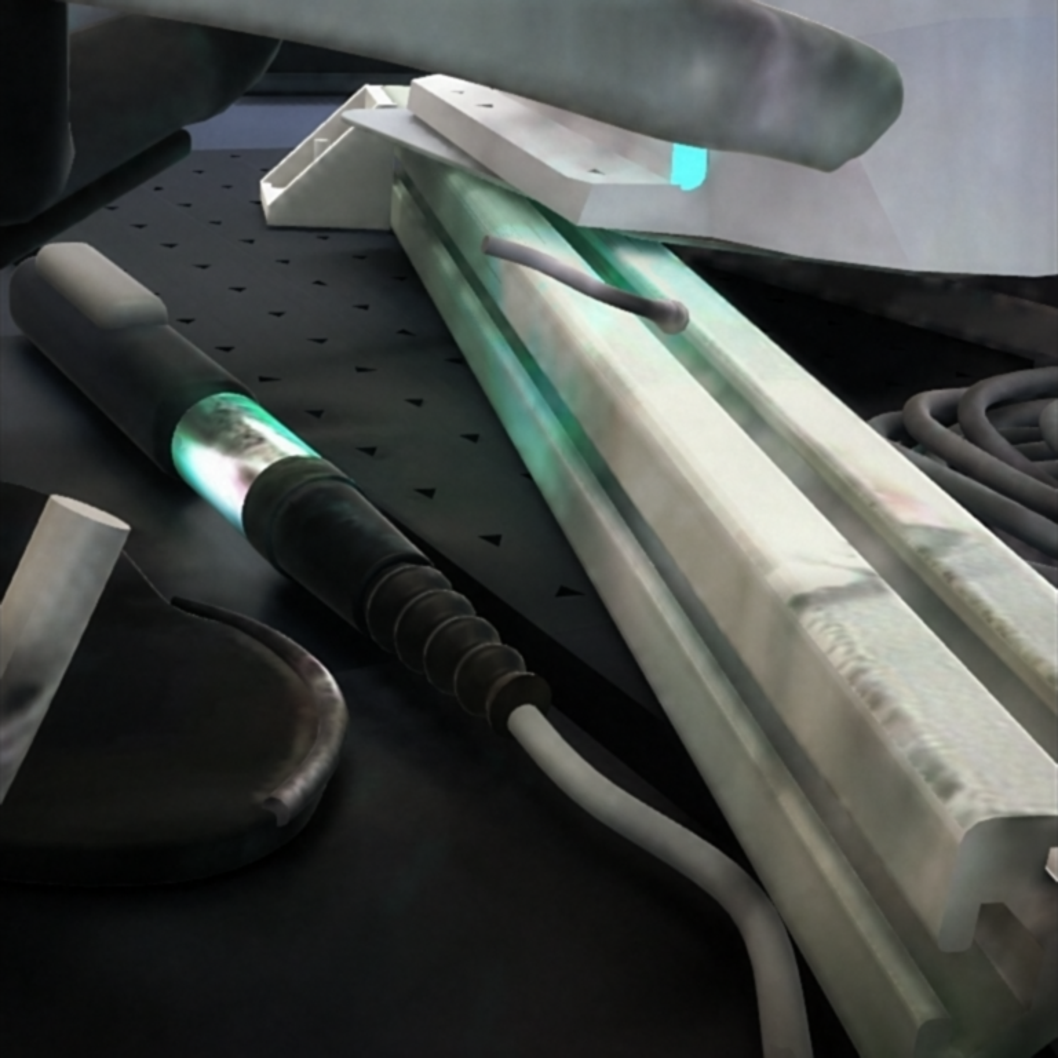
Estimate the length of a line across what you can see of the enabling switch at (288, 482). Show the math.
Real size: about 2.1 cm
Opposite edges: (240, 534), (316, 453)
Size in the image = sqrt((316 - 240)^2 + (534 - 453)^2) = 111 px
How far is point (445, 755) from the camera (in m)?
0.267
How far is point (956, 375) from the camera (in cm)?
45.4
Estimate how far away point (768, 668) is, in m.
0.214
